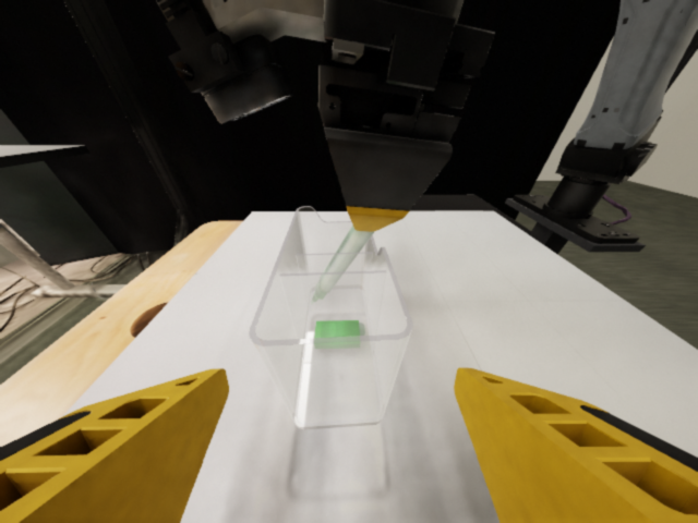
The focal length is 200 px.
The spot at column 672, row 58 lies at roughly 20.5cm from the camera.
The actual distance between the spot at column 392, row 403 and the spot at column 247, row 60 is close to 21.5cm.
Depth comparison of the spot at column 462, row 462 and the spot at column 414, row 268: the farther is the spot at column 414, row 268.
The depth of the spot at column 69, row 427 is 4.9cm.
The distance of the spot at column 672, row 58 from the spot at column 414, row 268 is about 33.0cm.
